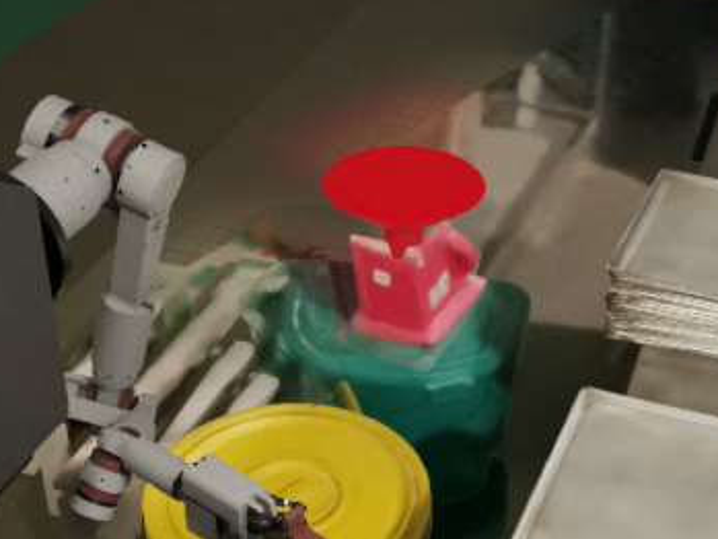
### Quick check: how far is the silver baking tray seen at (704, 484) from the spot at pixel (700, 274)?
Close to 0.4 m.

### Tell which is farther away: the red disc seen at (396, 200) or the silver baking tray seen at (704, 484).
It would be the red disc.

### From where this photo was taken, how far away is the spot at pixel (276, 400)?
The depth is 2.8 m.

### I need to know: is the spot at pixel (120, 151) nearer the camera than the spot at pixel (9, 223) is?
No.

